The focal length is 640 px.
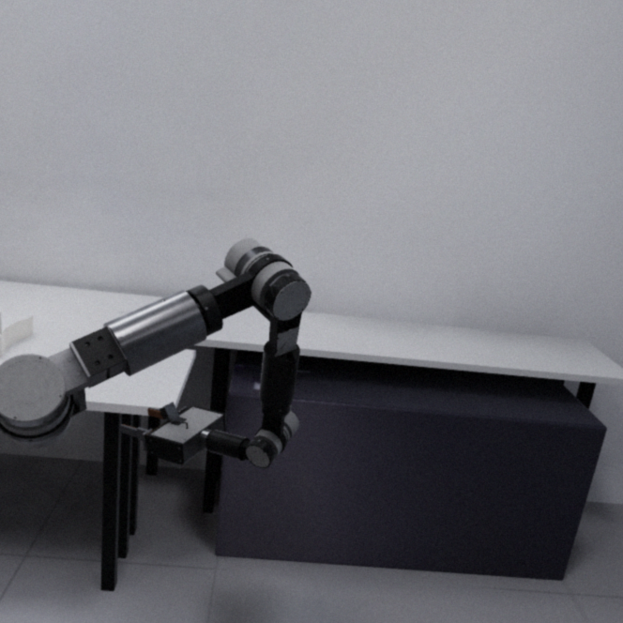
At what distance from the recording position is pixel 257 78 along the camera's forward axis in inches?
85.89

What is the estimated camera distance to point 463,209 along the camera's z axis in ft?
7.67

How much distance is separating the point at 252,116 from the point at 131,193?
19.96 inches

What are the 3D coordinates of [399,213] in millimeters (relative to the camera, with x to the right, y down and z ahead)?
(320, -357, 2333)

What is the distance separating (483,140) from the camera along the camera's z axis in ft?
7.44

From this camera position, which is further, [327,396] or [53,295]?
[53,295]

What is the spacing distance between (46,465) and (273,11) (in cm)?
187.9

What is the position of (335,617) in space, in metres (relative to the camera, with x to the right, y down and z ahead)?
(0.072, 0.926, 1.908)

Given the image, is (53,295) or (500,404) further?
(53,295)

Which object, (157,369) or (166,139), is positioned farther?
(166,139)

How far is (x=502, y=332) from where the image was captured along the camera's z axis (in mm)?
2472

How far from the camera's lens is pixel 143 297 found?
2351mm

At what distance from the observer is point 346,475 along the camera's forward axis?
203.5 cm

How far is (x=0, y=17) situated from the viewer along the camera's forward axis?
6.887 feet

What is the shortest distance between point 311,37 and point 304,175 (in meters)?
0.45

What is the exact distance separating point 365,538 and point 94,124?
5.497 ft

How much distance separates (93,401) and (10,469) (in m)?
1.20

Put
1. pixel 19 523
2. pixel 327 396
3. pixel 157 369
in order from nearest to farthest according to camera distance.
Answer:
pixel 157 369 < pixel 327 396 < pixel 19 523

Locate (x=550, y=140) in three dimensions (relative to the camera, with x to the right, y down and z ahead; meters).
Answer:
(0.848, -0.608, 2.277)

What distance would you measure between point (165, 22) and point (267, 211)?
69.8cm

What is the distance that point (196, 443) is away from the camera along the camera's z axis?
4.001ft

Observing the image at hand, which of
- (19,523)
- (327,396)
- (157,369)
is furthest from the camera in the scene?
(19,523)

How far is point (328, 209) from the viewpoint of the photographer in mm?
2320
